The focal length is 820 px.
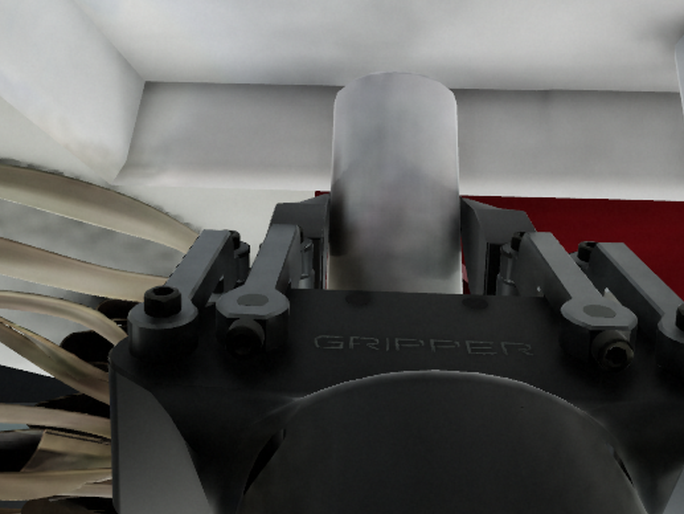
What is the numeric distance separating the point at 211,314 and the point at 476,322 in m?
0.04

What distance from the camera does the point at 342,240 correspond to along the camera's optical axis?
213mm

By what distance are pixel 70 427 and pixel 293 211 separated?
37.8 cm

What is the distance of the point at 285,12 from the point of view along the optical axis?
0.779ft

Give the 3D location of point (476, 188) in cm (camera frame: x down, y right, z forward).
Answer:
(-2.4, 4.6, 27.8)

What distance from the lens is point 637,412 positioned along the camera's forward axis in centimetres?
11.3

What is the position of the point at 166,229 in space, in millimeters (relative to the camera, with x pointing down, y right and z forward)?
(-16, -93, 436)

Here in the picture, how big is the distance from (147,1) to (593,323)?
0.17m

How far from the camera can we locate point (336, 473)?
0.08m

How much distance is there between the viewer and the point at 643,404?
0.11m

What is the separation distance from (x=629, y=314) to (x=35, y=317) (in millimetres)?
654

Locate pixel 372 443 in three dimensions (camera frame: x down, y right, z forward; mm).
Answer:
(18, 3, 85)

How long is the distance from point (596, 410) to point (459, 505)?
4.4 cm

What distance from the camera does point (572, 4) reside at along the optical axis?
0.747ft

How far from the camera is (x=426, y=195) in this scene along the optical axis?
0.21m

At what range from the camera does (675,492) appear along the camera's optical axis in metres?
0.11

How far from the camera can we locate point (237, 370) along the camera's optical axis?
0.12 m
